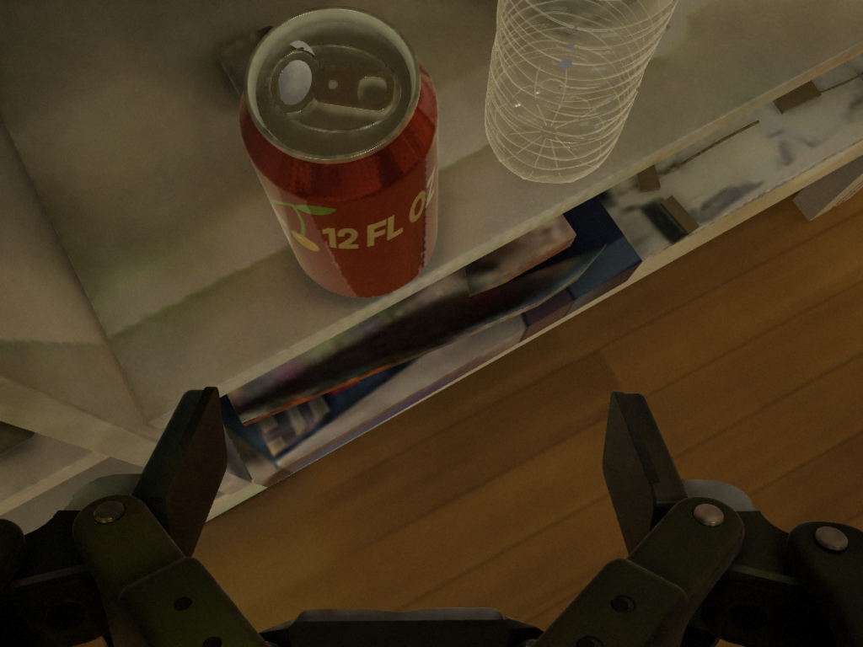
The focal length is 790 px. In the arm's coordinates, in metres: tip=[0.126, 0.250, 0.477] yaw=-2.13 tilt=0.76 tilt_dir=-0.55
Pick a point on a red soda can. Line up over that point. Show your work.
Red soda can: at (377, 230)
Spot straight below the gripper: (432, 508)
Gap right in the image ≈ -0.015 m
Gap up in the image ≈ 0.071 m
Image right, in the arm's axes = (cos(yaw), sin(yaw)) = (cos(-2.13), sin(-2.13)) = (-0.531, -0.848)
Image up, in the arm's axes = (-sin(yaw), cos(yaw)) = (0.848, -0.531)
Move = gap right * image right + gap up * image up = -0.015 * (-0.531, -0.848) + 0.071 * (0.848, -0.531) = (0.068, -0.025) m
Goal = tip + move = (0.126, 0.250) + (0.068, -0.025) = (0.194, 0.225) m
Length of the move = sqrt(0.068^2 + (-0.025)^2) = 0.072 m
Lined up already (within 0.02 m)? 0.072 >= 0.02, so no
